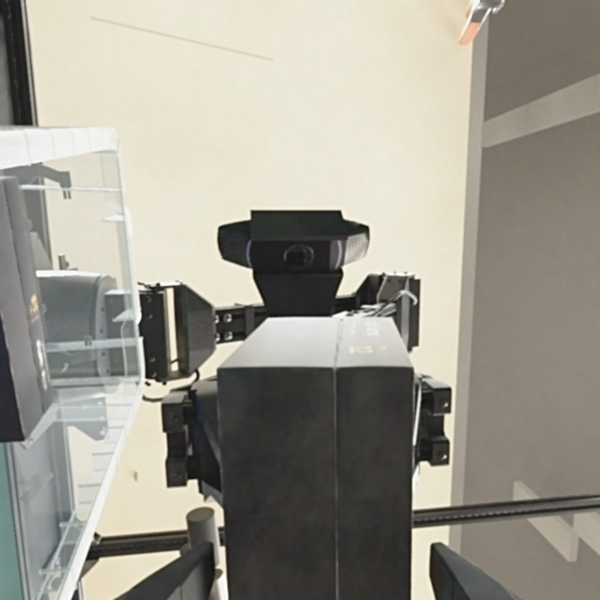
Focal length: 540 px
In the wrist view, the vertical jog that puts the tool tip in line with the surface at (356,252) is 9 cm up.
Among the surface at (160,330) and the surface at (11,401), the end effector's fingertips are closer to the surface at (11,401).
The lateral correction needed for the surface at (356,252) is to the right.
